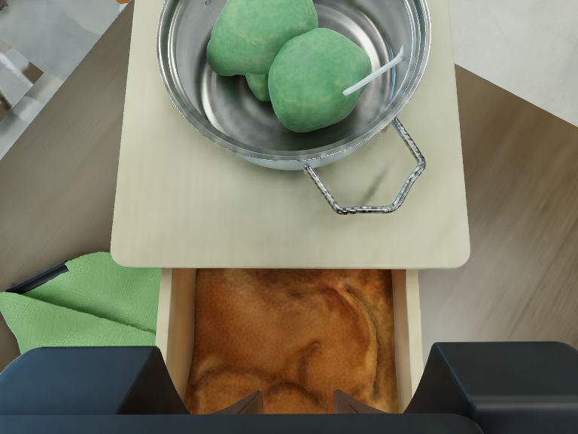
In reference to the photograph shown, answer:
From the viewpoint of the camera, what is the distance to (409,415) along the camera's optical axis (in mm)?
37

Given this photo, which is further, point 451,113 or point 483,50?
point 483,50

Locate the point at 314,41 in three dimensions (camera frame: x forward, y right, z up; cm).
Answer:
(12.2, 0.9, 6.1)

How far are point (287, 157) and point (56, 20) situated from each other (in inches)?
55.04

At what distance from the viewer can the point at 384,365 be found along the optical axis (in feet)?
0.55

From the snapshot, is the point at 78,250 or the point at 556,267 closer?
the point at 556,267

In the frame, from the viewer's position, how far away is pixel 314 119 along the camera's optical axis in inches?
4.96

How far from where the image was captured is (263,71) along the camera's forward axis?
140 mm

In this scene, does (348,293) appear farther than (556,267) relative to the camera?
No

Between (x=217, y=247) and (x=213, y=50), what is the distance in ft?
0.26

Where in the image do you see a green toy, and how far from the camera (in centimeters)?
(264, 50), 13.1 centimeters

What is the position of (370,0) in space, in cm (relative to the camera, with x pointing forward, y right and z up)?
(15.0, 3.5, 9.2)

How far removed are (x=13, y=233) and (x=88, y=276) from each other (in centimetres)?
7.3

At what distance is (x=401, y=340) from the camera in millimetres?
157

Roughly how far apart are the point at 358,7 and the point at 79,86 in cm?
24.2

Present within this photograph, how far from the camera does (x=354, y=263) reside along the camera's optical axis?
140mm

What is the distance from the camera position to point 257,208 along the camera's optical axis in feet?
0.48

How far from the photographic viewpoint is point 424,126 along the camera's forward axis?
149 mm
